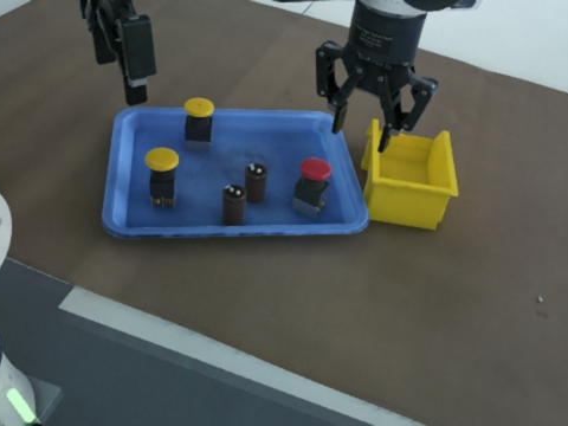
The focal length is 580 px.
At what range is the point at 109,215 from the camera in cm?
71.2

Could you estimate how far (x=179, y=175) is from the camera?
81.2 cm

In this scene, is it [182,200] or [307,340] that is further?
[182,200]

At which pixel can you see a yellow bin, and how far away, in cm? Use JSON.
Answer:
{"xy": [408, 176], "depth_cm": 86.5}

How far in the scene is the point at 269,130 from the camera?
2.984ft

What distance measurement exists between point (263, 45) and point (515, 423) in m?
0.80

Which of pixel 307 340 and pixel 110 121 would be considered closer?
pixel 307 340

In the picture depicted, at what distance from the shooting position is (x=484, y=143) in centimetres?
95.7

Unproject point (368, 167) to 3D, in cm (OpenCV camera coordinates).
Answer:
(12.6, -6.8, 86.3)

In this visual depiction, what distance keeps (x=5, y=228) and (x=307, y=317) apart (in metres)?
0.35

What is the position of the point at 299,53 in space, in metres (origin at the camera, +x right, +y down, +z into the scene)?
(0.030, -0.301, 1.106)

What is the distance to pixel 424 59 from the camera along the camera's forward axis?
1144mm

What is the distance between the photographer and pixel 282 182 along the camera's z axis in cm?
82.4

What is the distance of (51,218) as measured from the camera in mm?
735

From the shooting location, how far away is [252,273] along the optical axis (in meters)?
0.70

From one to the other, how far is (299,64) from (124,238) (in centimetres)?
51.7

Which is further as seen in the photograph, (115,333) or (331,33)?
(331,33)

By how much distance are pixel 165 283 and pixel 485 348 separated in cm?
37.5
